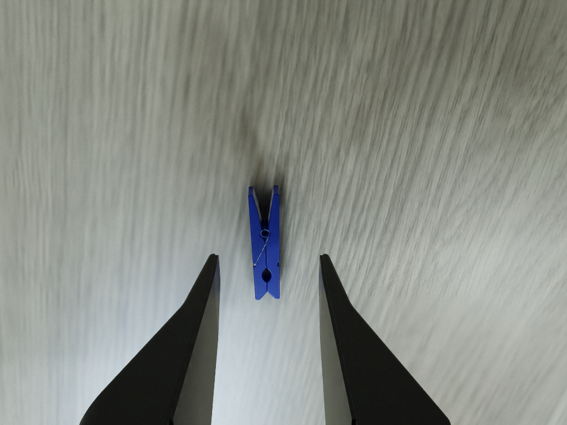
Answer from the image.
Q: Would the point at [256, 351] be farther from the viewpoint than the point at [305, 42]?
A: Yes.
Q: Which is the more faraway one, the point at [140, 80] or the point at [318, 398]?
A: The point at [318, 398].
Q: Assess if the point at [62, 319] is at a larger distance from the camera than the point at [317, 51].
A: Yes.
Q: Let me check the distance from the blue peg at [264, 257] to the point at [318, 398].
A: About 84 mm.
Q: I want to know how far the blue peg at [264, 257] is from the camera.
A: About 210 mm.
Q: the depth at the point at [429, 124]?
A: About 198 mm.
